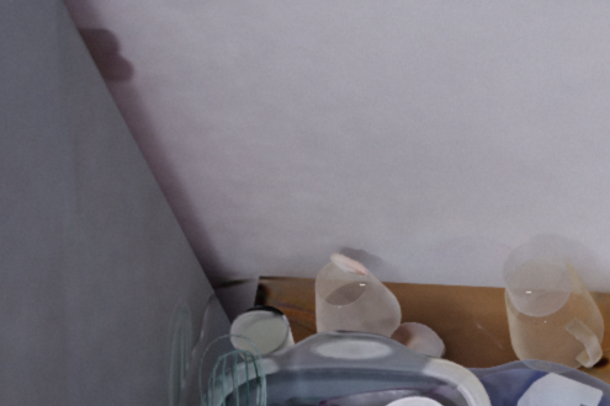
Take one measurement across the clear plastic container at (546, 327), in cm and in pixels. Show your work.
True size ≈ 9.3 cm
Edge pixels: (511, 344), (596, 305)
Apparent size = sqrt((596 - 511)^2 + (344 - 305)^2) = 94 px
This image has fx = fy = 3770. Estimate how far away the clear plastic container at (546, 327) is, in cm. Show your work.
Depth = focal length * true size / apparent size = 3770 * 9.3 / 94 = 373.0 cm
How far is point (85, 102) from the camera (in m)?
3.370
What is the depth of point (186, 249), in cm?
368.8
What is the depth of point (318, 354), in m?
3.662
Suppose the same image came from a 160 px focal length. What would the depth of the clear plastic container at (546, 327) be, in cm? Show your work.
Depth = focal length * true size / apparent size = 160 * 9.3 / 94 = 15.8 cm
